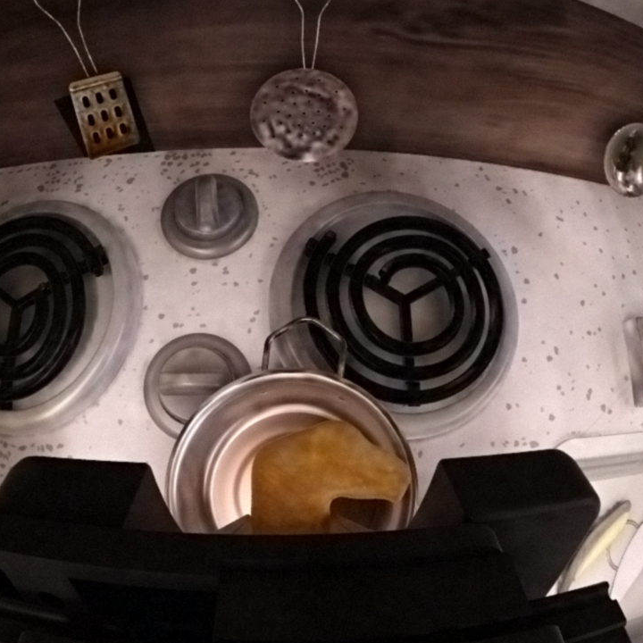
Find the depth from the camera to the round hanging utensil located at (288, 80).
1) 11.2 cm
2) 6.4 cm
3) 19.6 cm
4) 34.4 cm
3)
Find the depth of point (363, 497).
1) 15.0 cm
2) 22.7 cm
1)
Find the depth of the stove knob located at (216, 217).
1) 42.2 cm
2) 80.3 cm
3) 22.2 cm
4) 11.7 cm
3)
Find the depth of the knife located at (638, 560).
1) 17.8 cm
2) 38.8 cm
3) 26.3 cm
3)
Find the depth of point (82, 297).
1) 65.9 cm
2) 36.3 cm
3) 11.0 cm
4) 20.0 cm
4)
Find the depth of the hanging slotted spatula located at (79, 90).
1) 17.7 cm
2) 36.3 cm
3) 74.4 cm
1)
